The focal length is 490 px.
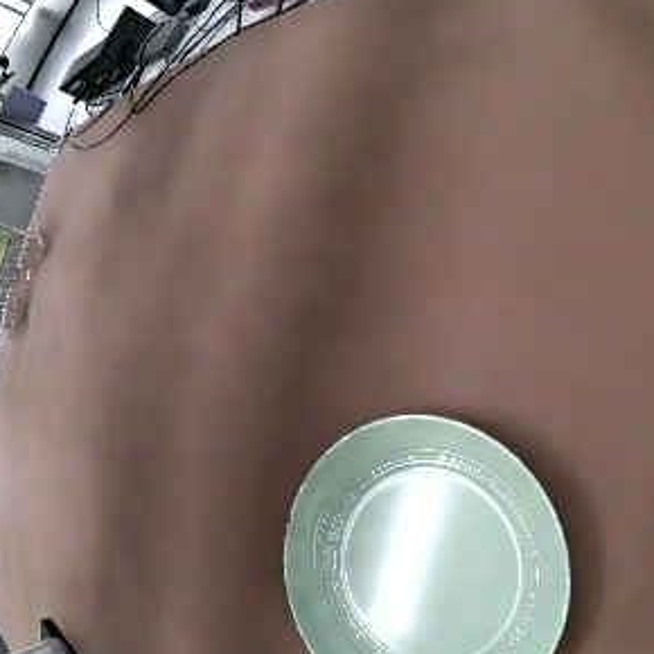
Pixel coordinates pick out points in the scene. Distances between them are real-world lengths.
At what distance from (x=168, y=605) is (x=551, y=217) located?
1.623 feet

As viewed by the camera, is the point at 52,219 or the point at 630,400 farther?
the point at 52,219

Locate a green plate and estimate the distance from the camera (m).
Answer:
[485,549], 0.260 m

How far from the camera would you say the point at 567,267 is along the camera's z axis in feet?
0.913

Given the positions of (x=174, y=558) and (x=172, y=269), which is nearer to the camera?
(x=174, y=558)

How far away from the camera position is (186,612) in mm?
412

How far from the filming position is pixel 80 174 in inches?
34.60

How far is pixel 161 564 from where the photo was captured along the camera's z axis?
449 mm

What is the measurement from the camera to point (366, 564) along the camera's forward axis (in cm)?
30.6

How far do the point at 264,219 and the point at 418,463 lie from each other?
27.5 cm

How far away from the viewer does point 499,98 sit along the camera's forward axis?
0.338 metres

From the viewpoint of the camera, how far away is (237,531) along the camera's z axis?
39.1cm

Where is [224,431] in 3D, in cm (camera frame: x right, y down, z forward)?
(-9.3, 9.2, 42.8)

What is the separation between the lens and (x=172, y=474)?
1.522 feet

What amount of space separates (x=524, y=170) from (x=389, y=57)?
20.0 centimetres

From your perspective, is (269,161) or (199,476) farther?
(269,161)

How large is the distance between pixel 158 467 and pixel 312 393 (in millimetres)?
218

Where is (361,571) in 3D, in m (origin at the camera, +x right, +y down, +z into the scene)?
(0.023, 0.167, 0.307)
